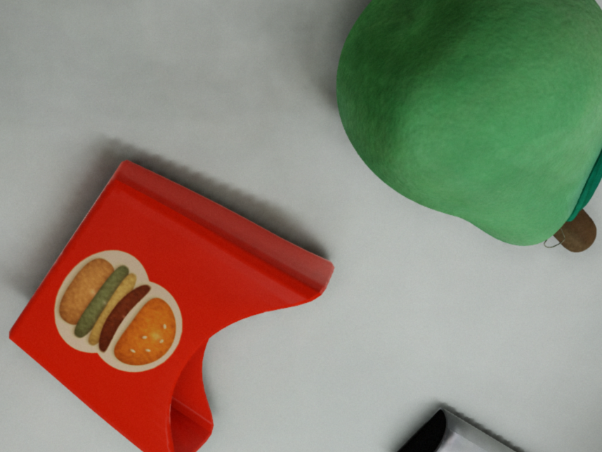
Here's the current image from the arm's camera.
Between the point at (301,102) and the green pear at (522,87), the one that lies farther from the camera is the point at (301,102).
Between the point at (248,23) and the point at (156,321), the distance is 9 cm.
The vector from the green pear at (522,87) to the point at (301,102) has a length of 8 cm.
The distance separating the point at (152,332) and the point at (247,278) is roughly 3 cm.
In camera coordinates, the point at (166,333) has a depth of 19 cm.
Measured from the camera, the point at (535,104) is 14 cm away.
